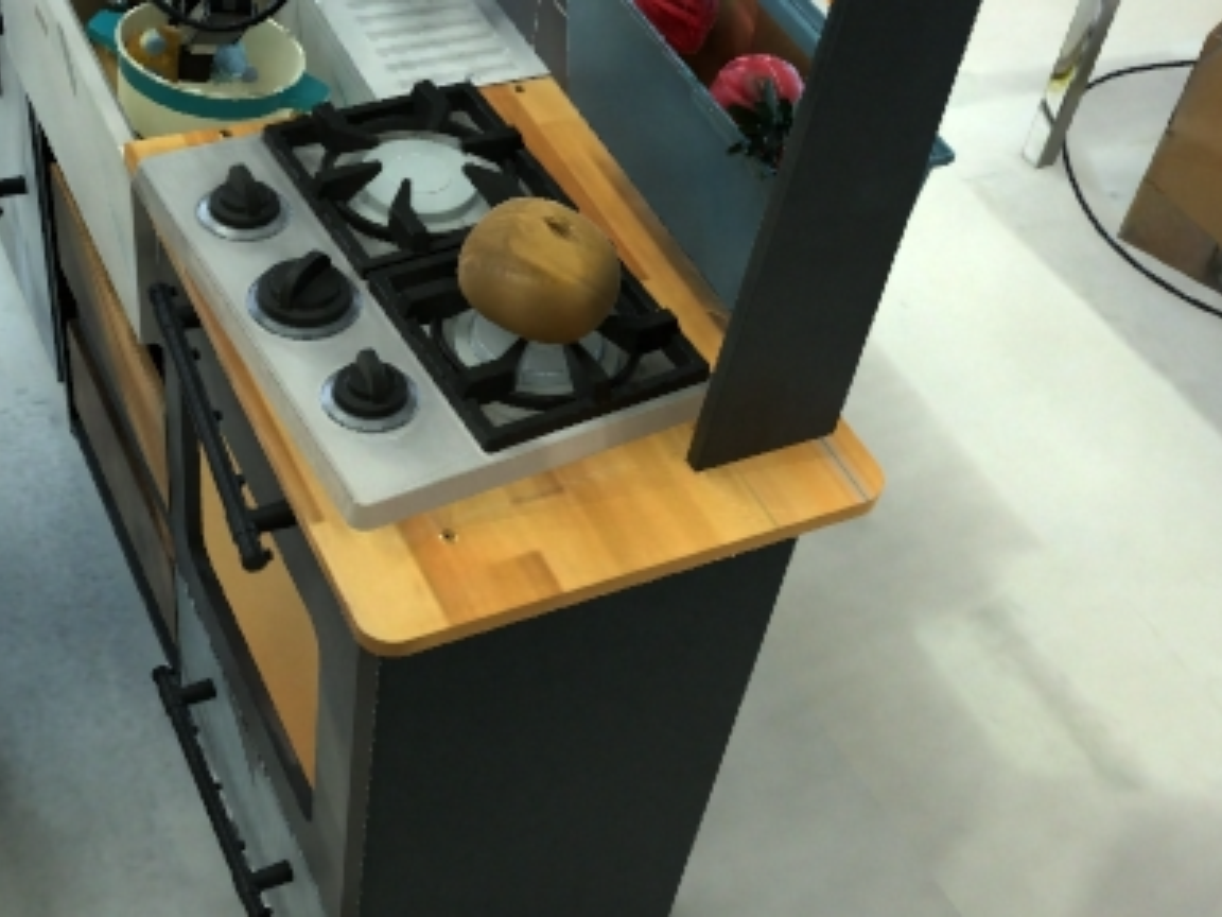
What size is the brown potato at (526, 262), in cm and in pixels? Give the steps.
True size ~ 8.3 cm
Opposite edges: (471, 229), (608, 312)
Size in pixels = sqrt((608 - 471)**2 + (312 - 229)**2) = 160 px
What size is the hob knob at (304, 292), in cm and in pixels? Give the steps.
True size ~ 5.0 cm
Opposite edges: (264, 313), (343, 274)
Size in pixels = sqrt((343 - 264)**2 + (313 - 274)**2) = 88 px
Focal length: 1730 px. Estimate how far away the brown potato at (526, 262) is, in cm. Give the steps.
Depth = focal length * true size / size in pixels = 1730 * 8.3 / 160 = 89.7 cm
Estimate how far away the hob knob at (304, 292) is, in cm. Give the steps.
Depth = focal length * true size / size in pixels = 1730 * 5.0 / 88 = 98.3 cm
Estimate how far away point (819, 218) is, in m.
0.811
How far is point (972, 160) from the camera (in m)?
2.194
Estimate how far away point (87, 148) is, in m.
1.124
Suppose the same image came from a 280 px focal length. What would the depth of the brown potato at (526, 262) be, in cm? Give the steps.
Depth = focal length * true size / size in pixels = 280 * 8.3 / 160 = 14.5 cm
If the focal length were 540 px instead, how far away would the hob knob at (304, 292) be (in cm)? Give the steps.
Depth = focal length * true size / size in pixels = 540 * 5.0 / 88 = 30.7 cm
